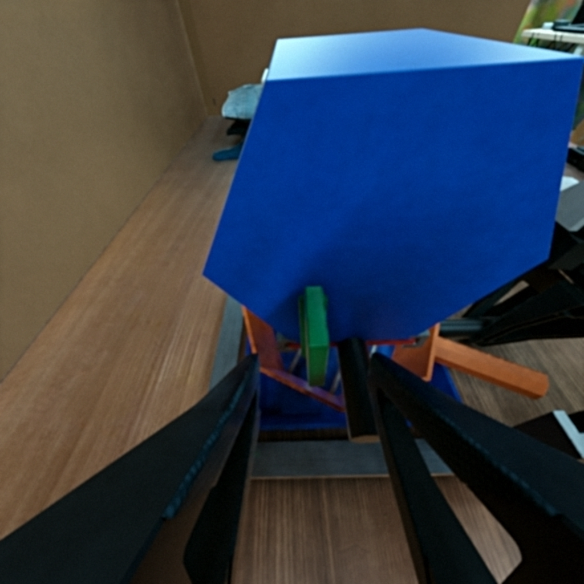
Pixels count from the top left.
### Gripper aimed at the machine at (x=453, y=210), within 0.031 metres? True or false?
False.

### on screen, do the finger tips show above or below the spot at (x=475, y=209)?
The finger tips appear below the spot at (x=475, y=209) in the frame.

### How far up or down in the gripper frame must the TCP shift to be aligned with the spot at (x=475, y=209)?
You need 0.055 metres up.

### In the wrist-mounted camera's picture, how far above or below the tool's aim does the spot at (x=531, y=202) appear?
Offset is 0.057 metres up.

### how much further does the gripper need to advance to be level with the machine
Estimated 0.009 metres.

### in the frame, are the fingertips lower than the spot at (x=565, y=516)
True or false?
False.

